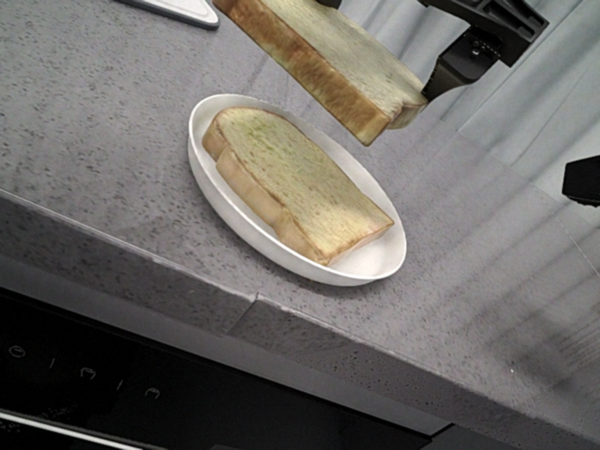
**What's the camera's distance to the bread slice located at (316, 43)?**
I'd say 23.2cm.

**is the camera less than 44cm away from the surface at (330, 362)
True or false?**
True

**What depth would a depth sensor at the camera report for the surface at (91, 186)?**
Roughly 23.2cm.

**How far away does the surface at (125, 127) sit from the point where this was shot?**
It's about 28.1cm away.

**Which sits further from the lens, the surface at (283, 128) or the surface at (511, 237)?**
The surface at (511, 237) is further away.

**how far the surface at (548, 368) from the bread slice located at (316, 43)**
The distance is about 33.2cm.

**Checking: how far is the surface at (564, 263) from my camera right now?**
Roughly 64.5cm.

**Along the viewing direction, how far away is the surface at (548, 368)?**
The camera is 38.6cm from the surface at (548, 368).

